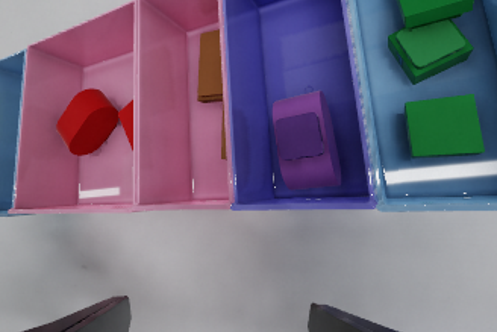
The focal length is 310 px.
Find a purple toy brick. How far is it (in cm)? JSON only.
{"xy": [296, 119], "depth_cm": 19.7}
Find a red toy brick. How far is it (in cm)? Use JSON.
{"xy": [85, 134], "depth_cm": 31.2}
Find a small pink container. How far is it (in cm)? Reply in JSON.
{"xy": [190, 144], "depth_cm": 28.6}
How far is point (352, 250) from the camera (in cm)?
21.3
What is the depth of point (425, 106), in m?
0.180
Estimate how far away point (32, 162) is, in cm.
31.0
